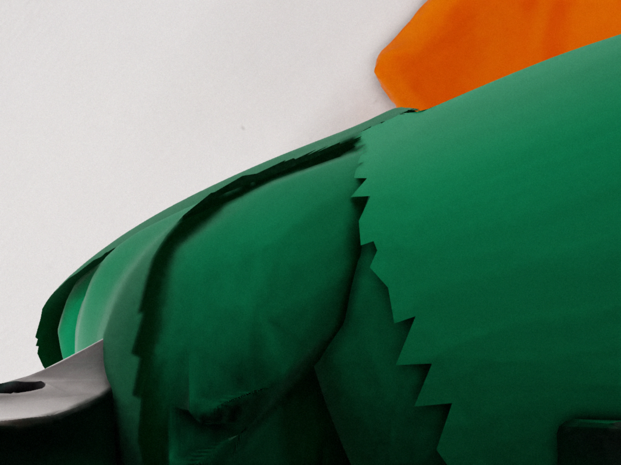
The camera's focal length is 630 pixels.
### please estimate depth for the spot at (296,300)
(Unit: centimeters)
6.4cm

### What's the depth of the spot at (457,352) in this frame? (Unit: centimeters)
6.0cm

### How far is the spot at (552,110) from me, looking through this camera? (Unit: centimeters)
7.0cm

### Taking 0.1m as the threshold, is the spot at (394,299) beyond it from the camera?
no

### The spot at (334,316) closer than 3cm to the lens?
no

